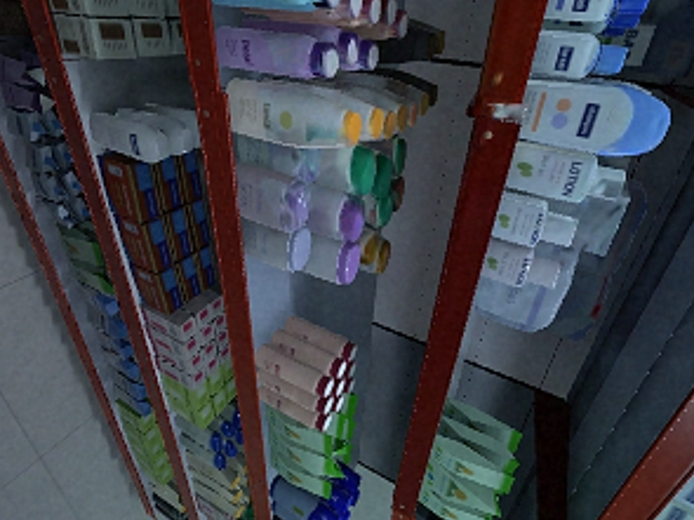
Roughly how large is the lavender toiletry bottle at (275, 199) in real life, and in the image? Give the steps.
Actual span ≈ 10.0 cm
Edge pixels: (238, 187), (307, 210)
Apparent span = √((307 - 238)² + (210 - 187)²) = 73 px
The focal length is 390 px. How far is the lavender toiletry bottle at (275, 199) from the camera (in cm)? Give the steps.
Depth = focal length · actual span / apparent span = 390 · 10.0 / 73 = 53.4 cm
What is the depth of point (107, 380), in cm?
118.1
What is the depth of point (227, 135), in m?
0.487
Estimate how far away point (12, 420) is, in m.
1.093
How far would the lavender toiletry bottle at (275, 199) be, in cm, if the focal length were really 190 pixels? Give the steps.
Depth = focal length · actual span / apparent span = 190 · 10.0 / 73 = 26.0 cm
